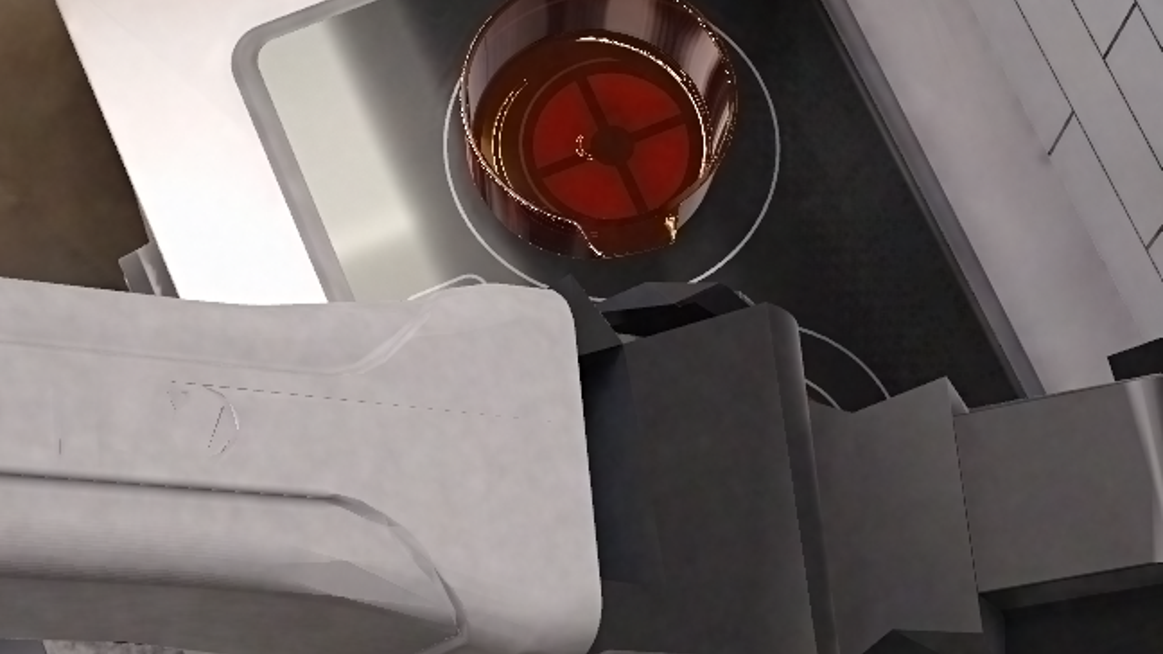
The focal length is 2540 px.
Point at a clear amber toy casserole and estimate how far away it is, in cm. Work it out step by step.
Position in the image: (571, 69)
Edge pixels: (475, 37), (709, 185)
Size in the image = √((709 - 475)² + (185 - 37)²) = 277 px
Real size ≈ 8.6 cm
Depth = focal length · real size / size in the image = 2540 · 8.6 / 277 = 78.9 cm
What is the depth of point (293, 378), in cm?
39.9
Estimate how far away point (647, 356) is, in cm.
44.1
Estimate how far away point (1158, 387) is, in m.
0.468
